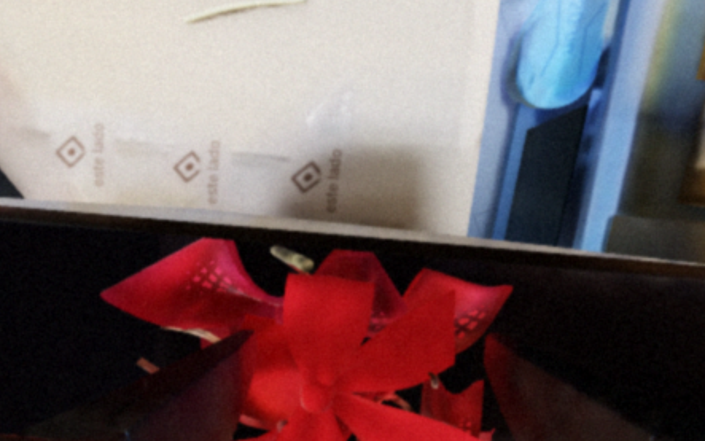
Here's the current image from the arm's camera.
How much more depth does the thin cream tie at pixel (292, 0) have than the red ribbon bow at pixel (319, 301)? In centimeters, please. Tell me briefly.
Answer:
5.1 cm, approximately.
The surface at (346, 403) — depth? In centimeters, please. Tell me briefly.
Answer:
Roughly 11.8 cm.
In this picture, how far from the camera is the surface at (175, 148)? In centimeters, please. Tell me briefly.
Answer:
16.7 cm or so.
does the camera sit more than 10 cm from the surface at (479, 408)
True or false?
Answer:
True.
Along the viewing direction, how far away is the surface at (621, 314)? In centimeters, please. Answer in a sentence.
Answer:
Its depth is about 9.2 cm.
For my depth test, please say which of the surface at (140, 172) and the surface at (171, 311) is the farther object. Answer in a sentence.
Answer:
The surface at (140, 172) is deeper.
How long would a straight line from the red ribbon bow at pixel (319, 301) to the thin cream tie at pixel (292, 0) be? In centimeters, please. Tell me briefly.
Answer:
roughly 12.9 cm
